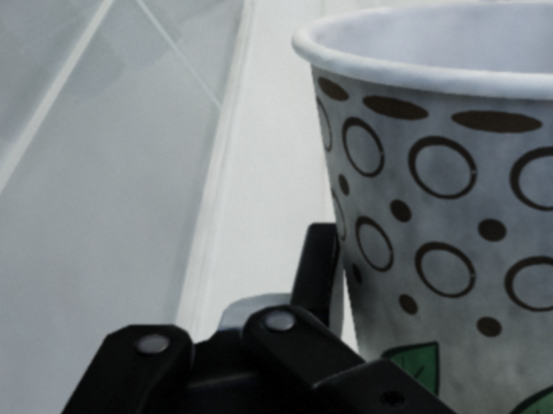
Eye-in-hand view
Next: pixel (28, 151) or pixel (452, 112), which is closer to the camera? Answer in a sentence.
Between pixel (28, 151) and pixel (452, 112), the one closer to the camera is pixel (452, 112).
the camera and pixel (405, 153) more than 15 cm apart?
no
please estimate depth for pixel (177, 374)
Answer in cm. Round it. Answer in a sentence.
In this image, the depth of pixel (177, 374) is roughly 11 cm.
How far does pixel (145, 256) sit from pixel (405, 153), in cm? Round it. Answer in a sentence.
distance from pixel (405, 153) to pixel (145, 256) is roughly 24 cm
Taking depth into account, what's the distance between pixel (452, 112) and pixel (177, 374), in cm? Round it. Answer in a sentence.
From pixel (452, 112) to pixel (177, 374) it is 5 cm.
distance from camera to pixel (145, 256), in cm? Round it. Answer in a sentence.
The camera sees pixel (145, 256) at a depth of 34 cm.
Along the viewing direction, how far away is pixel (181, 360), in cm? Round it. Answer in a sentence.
Pixel (181, 360) is at a depth of 11 cm.
